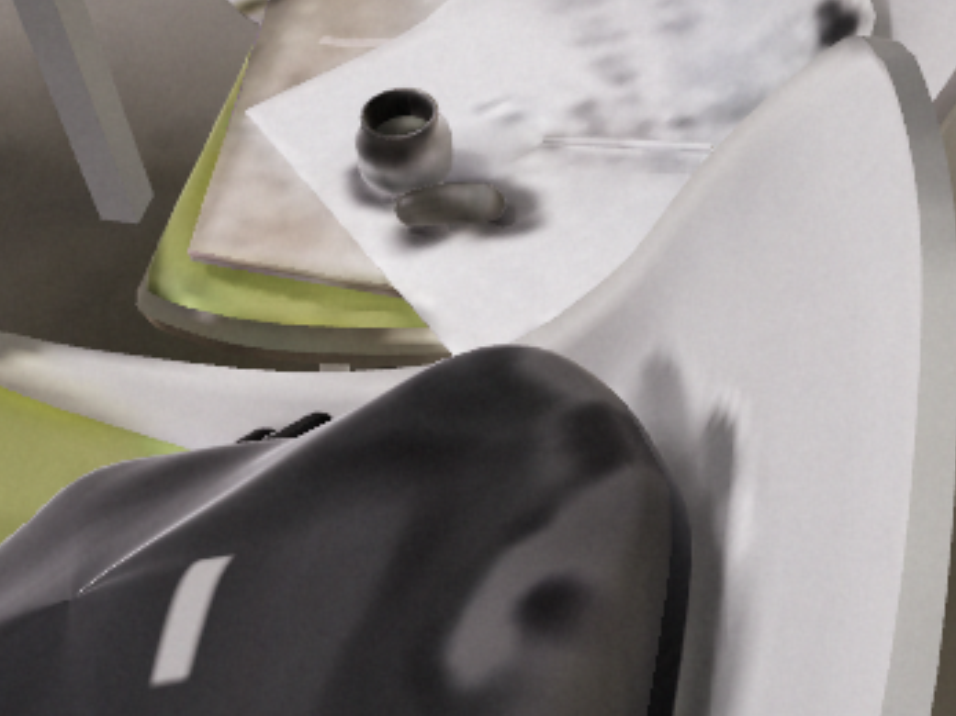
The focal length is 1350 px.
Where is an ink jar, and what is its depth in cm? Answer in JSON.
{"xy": [398, 147], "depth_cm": 83.0}
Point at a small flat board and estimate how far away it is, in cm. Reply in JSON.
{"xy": [252, 205], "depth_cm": 88.0}
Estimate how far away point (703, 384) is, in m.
0.506
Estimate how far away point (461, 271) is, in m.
0.799
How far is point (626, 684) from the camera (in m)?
0.367
